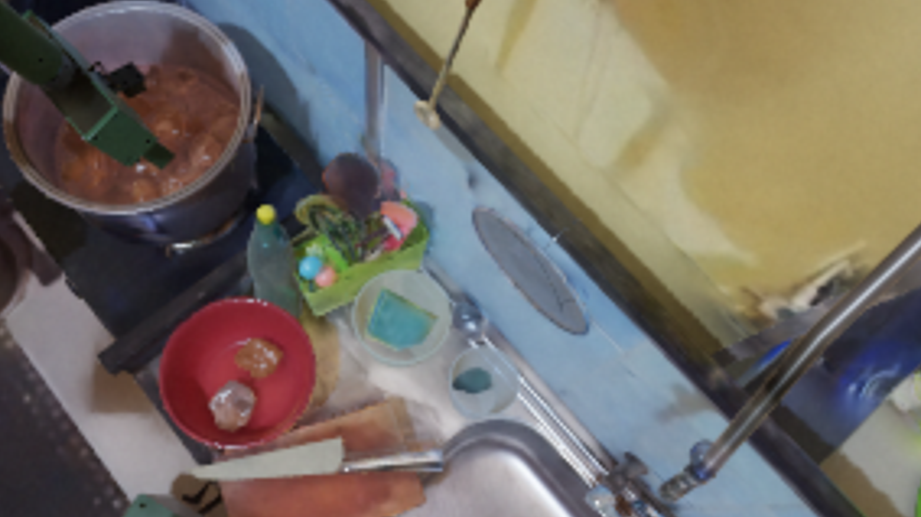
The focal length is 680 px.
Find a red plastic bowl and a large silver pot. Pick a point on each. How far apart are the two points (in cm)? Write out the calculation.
Red plastic bowl: at (213, 333), depth: about 93.1 cm
Large silver pot: at (187, 209), depth: about 86.1 cm
Offset across the image: about 15.9 cm
Depth offset = 93.1 - 86.1 = 7.0 cm
Distance = sqrt(offset across the image^2 + depth offset^2) = sqrt(15.9^2 + 7.0^2) = 17.4 cm
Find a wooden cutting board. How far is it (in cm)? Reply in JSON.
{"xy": [278, 515], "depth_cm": 84.1}
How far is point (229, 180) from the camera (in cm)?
88.4
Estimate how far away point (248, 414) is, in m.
0.915
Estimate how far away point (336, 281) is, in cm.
87.5
